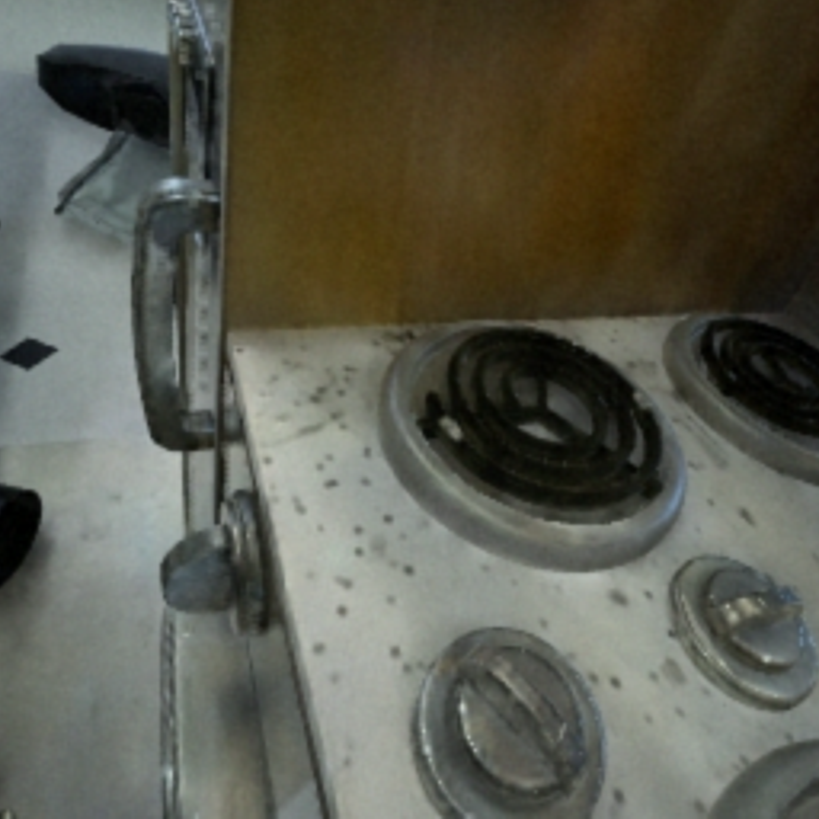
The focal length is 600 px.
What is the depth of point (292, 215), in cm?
23.2
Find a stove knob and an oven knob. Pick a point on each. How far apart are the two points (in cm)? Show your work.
Stove knob: pixel (763, 625), depth ≈ 20.0 cm
Oven knob: pixel (206, 571), depth ≈ 21.4 cm
Gap in the image plane ≈ 19.2 cm
Depth gap = 21.4 - 20.0 = 1.4 cm
Total distance = √(gap in the image plane² + depth gap²) = √(19.2² + 1.4²) = 19.3 cm
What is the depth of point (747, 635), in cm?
19.6
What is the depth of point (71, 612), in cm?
66.1
